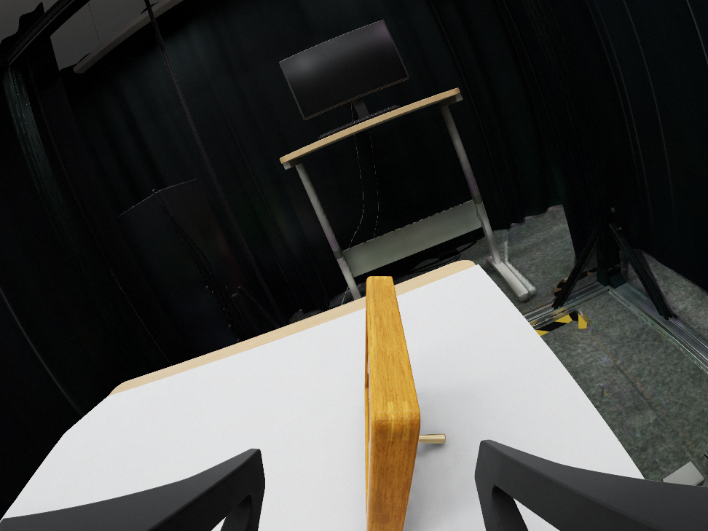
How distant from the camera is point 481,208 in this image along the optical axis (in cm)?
180.3

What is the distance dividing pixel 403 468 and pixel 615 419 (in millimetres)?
1087

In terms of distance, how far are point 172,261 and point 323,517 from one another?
5.981 feet

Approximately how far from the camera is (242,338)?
6.222 feet

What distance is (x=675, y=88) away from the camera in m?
0.829

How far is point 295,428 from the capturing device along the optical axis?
34.4 cm

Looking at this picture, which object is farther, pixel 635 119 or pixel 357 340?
pixel 635 119

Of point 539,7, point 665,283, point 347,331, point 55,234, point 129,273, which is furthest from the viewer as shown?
point 129,273

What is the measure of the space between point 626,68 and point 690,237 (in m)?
0.713

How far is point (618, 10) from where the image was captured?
931 mm

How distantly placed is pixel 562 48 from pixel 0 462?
268.1cm

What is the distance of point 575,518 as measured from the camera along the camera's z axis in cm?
4.5

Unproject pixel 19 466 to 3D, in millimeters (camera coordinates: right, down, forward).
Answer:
(-1387, 834, 946)

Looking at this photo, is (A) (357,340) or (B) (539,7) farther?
(B) (539,7)

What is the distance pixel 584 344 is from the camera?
1202 millimetres

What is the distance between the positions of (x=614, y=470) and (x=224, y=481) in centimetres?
22.8

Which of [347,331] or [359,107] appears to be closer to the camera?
[347,331]

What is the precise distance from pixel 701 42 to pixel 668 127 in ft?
1.241

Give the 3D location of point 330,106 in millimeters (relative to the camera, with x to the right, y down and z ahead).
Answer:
(-112, -744, 1647)

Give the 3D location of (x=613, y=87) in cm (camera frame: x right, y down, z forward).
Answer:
(115.2, -79.1, 125.1)

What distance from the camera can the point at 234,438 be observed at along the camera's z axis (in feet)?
1.190

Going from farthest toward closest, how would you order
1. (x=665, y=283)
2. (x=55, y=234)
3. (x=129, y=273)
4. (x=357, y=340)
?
(x=129, y=273)
(x=55, y=234)
(x=665, y=283)
(x=357, y=340)

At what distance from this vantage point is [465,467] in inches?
8.99
